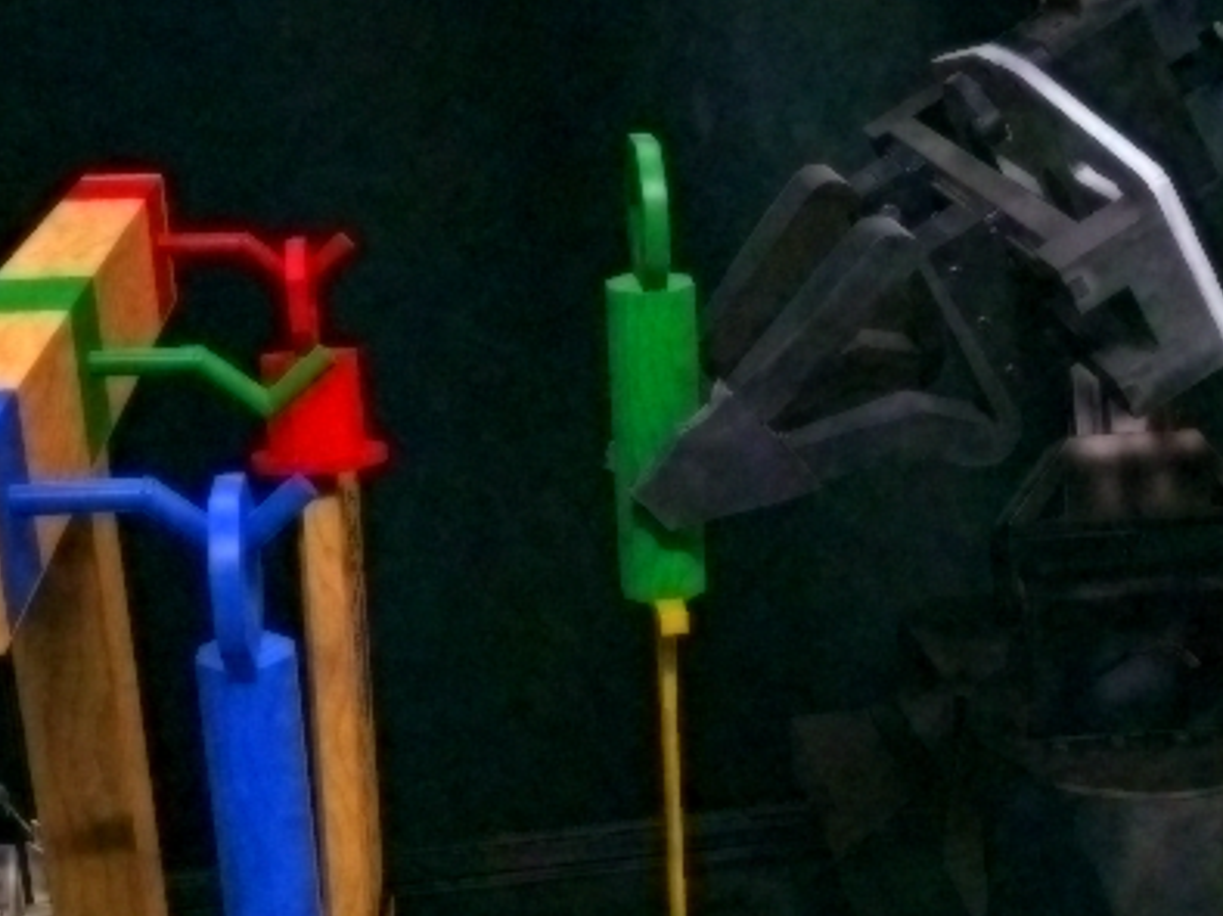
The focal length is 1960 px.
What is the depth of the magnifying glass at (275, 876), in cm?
34.4
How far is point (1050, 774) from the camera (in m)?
0.697
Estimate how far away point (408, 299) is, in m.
0.763
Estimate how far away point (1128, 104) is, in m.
0.412
